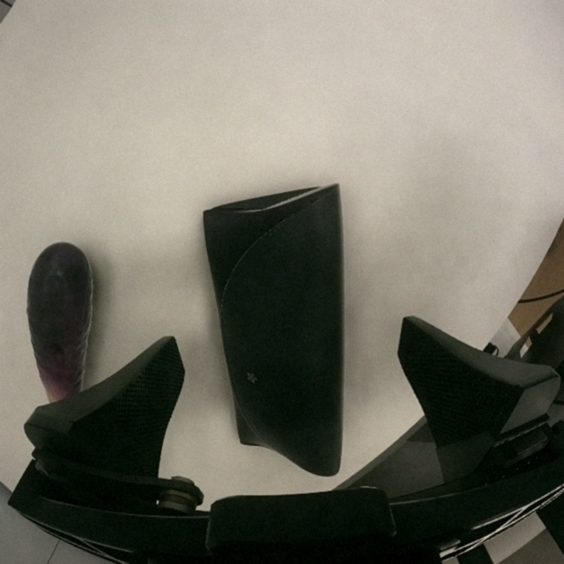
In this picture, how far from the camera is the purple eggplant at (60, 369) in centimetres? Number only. 13.7
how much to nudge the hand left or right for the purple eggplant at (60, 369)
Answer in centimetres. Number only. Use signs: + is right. -14.6
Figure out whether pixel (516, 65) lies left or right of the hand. right
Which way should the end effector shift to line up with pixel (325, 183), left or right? right
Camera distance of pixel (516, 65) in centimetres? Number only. 11.9
